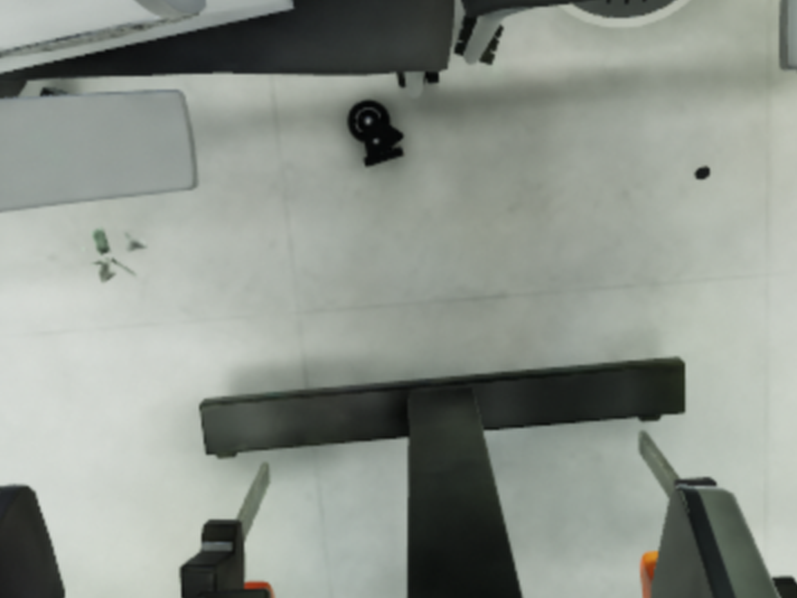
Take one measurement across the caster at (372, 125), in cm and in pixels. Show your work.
Physical size ≈ 7.9 cm
Edges: (360, 101), (389, 160)
Size in the image = √((389 − 360)² + (160 − 101)²) = 66 px
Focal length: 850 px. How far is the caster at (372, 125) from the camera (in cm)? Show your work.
Distance from the camera = focal length × physical size ÷ size in the image = 850 × 7.9 ÷ 66 = 101.7 cm
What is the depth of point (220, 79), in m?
1.05
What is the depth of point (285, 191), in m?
1.08
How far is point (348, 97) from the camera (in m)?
1.05
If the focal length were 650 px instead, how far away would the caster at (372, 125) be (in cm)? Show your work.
Distance from the camera = focal length × physical size ÷ size in the image = 650 × 7.9 ÷ 66 = 77.8 cm
